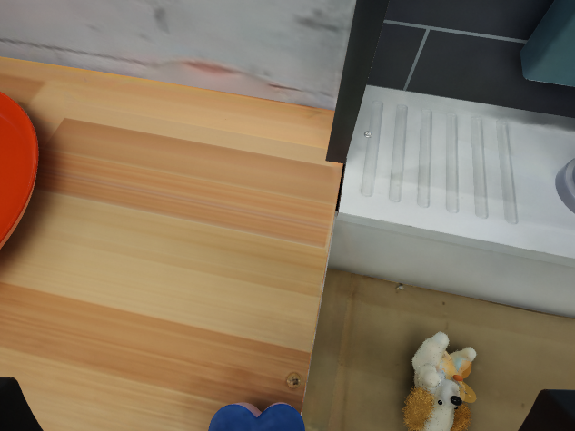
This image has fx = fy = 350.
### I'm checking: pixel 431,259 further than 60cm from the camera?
no

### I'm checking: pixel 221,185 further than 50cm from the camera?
no

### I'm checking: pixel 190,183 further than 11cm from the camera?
yes

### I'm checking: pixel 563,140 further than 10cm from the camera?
yes

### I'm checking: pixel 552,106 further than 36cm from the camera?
no

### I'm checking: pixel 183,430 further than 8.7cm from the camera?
yes

